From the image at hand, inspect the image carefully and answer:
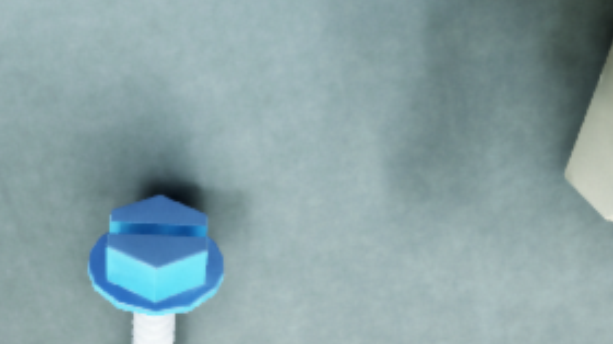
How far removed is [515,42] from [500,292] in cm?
7.2

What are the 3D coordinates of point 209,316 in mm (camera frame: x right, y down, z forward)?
(-28, 41, 235)

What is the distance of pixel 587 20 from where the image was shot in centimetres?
21.4

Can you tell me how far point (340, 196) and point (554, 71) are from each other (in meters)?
0.062

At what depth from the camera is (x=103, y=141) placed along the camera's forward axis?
0.212 m

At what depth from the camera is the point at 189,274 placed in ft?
0.652

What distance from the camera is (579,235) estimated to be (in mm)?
237

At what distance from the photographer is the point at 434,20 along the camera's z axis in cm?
21.0

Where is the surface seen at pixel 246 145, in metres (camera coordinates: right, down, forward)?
(-0.016, -0.007, 0.217)

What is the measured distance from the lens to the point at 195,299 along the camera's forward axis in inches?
7.84

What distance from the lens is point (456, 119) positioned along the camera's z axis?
0.220 meters

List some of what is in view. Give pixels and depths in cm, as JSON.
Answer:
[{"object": "blue headed bolt", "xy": [160, 277], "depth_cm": 19.3}]

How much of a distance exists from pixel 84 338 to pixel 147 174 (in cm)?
5.5

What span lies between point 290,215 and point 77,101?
0.208 feet

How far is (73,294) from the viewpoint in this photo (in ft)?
0.748
